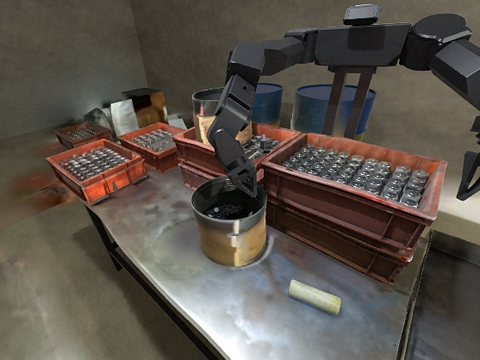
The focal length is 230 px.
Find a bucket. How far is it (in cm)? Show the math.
Pixel: (231, 245)
Opposite edges: (195, 221), (265, 221)
Span in the image = 265 − 195 = 70 px
Real span ≈ 20.0 cm
Distance = focal length × real span / span in the image = 230 × 20.0 / 70 = 65.7 cm
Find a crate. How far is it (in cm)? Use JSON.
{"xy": [364, 257], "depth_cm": 60.6}
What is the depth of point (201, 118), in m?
0.815
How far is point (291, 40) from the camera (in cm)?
80.3
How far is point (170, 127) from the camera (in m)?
1.421
